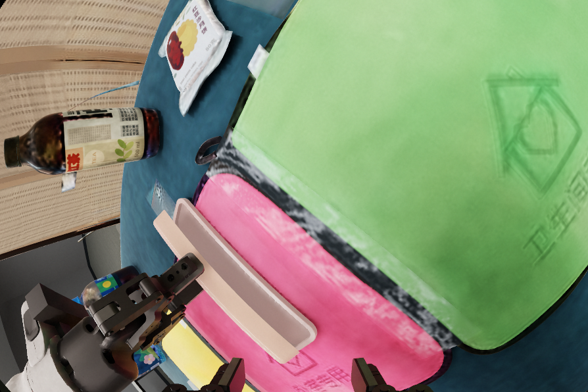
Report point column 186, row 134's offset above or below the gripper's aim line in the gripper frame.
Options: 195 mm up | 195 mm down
195 mm up
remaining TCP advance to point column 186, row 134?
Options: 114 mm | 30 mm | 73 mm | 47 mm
73 mm
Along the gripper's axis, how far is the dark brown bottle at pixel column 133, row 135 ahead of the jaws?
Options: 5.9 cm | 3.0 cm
5.9 cm
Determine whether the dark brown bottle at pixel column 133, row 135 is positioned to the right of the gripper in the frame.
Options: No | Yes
No
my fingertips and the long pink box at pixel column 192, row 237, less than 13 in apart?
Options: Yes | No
Yes
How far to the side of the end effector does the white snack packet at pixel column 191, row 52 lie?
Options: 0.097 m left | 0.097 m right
0.097 m left
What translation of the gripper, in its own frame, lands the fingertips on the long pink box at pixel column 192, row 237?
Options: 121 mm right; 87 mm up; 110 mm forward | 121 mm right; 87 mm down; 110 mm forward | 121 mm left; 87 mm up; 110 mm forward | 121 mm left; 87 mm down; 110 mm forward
121 mm left; 87 mm up; 110 mm forward
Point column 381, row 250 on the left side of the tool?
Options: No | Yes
No
